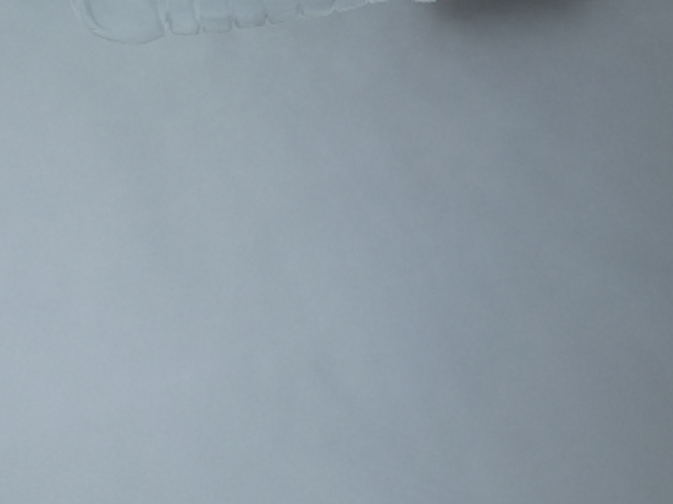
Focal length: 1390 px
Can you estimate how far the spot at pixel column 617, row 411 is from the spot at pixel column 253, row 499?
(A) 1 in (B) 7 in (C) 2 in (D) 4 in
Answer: (D)
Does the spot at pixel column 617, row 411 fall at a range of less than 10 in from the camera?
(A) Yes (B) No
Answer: (B)
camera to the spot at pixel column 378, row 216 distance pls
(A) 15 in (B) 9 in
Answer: (A)
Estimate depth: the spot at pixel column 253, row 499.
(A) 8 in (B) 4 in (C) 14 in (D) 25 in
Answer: (C)
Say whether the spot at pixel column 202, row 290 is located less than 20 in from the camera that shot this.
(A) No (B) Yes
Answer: (B)
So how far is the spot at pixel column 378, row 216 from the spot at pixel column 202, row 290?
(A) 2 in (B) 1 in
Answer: (A)
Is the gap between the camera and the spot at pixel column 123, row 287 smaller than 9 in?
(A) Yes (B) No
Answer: (B)
